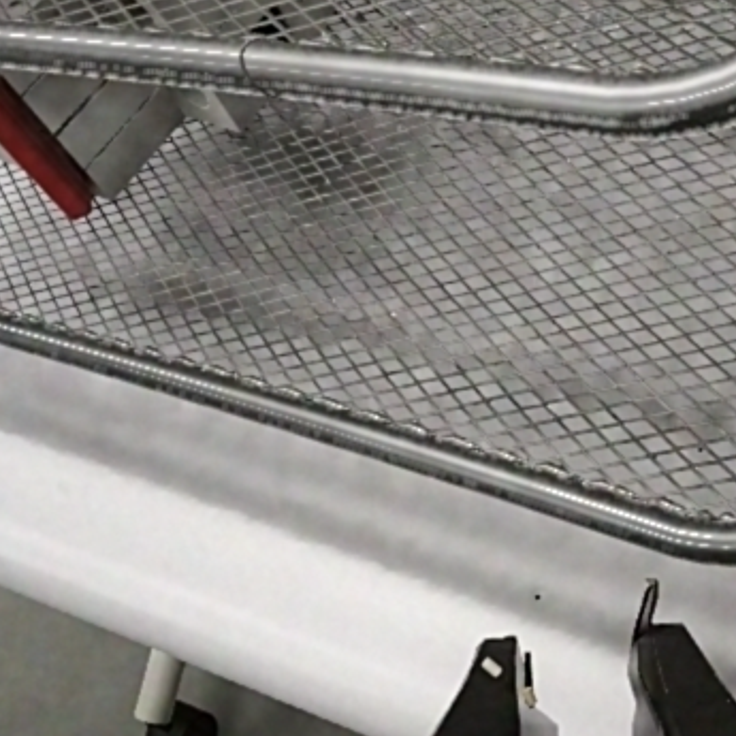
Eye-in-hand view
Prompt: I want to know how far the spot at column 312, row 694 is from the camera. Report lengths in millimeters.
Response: Looks like 196 mm.

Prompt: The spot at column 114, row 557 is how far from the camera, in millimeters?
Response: Looks like 225 mm.

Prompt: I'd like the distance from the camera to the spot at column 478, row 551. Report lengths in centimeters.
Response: About 18.9 cm from the camera.

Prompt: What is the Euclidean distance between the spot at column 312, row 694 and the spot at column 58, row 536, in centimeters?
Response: roughly 7.0 cm

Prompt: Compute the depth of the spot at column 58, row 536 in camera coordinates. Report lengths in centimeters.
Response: Close to 23.4 cm.

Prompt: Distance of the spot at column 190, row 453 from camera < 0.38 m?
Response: yes

